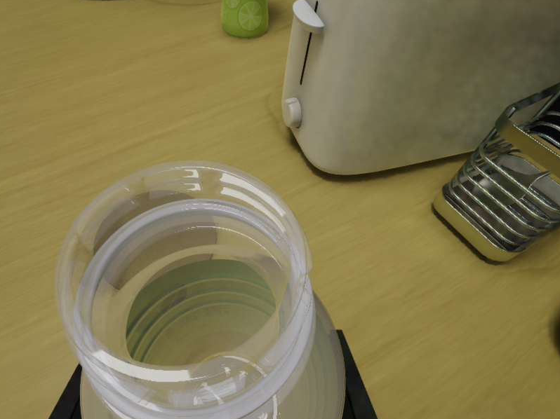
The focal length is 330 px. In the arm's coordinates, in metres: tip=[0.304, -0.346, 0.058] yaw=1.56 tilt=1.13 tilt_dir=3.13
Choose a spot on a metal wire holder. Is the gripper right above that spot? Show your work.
Metal wire holder: at (471, 220)
Where the gripper would land: (227, 385)
Offset right in the image ≈ 0.204 m
Offset up in the image ≈ 0.128 m
Image right, in the arm's axes = (cos(yaw), sin(yaw)) = (cos(1.56), sin(1.56)) = (0.011, 1.000)
Image up, in the arm's axes = (-sin(yaw), cos(yaw)) = (-1.000, 0.011)
Move = offset right · image right + offset up · image up = 0.204 · (0.011, 1.000) + 0.128 · (-1.000, 0.011) = (-0.126, 0.205) m
Target = tip + move = (0.304, -0.346) + (-0.126, 0.205) = (0.178, -0.141) m
Length of the move = √((-0.126)² + 0.205²) = 0.241 m
Lined up (within 0.02 m)? 0.241 ≥ 0.02, so no
